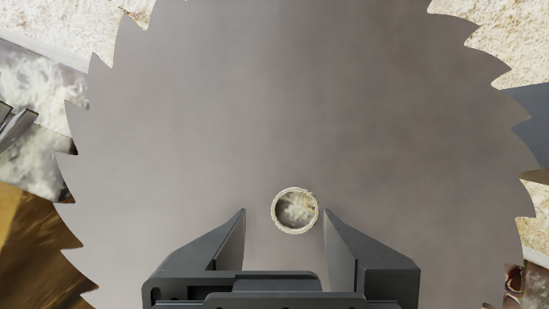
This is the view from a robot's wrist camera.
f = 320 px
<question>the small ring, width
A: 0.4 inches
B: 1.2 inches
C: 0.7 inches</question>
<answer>B</answer>
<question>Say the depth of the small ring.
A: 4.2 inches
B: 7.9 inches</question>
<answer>B</answer>
